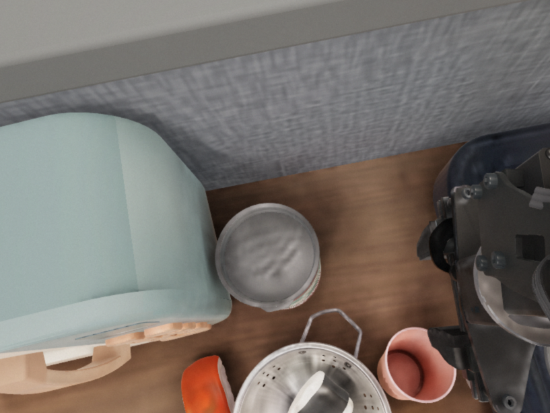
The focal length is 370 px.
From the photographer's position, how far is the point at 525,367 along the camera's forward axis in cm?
14.8

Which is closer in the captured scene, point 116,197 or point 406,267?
point 116,197

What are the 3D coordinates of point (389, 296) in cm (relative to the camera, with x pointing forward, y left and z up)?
(27.3, -8.8, -6.8)

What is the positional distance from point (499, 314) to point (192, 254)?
0.147 metres

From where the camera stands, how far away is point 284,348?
23.6cm

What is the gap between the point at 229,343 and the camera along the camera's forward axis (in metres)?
0.279

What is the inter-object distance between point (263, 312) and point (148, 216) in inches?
5.63

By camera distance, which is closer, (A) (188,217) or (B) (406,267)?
(A) (188,217)

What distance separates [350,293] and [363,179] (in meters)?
0.094

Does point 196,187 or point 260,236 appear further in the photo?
point 196,187

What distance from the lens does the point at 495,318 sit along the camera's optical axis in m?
0.117

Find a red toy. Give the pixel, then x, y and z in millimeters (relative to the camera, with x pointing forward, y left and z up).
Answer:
[204,406], at (240, 44, -130)

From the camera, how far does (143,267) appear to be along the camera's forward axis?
0.526 ft

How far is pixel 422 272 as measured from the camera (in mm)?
274

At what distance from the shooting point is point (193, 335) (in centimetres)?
28.4

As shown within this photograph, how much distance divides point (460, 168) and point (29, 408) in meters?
0.360

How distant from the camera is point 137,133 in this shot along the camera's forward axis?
187 millimetres

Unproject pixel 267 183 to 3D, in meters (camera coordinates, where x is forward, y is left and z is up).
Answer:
(0.313, 0.005, 0.019)
